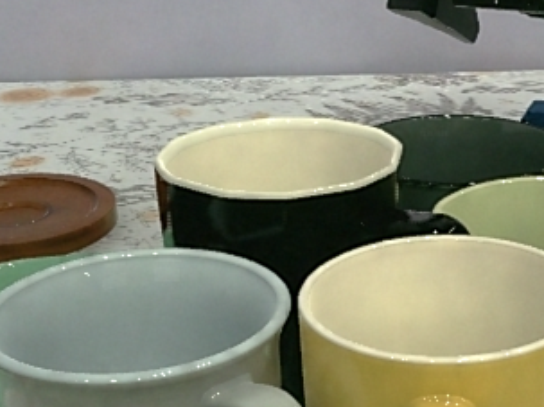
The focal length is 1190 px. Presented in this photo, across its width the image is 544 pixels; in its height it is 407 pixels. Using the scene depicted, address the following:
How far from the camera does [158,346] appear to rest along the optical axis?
0.387 metres

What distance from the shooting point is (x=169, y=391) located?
1.015ft

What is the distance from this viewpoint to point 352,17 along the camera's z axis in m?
0.949

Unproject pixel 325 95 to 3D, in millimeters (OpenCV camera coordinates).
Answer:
(41, -81, 903)

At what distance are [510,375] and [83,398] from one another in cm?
10.9

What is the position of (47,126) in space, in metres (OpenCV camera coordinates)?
(-0.155, -0.053, 0.862)

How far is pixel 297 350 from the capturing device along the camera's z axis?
1.291 feet

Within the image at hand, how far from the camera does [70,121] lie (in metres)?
0.872

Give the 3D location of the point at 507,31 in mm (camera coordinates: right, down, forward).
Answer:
(189, -139, 947)

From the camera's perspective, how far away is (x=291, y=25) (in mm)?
954

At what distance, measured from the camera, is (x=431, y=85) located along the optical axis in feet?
3.013

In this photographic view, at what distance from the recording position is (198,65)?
38.18 inches

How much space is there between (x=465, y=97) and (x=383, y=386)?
612 mm

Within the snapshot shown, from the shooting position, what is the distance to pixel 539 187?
44.4 cm
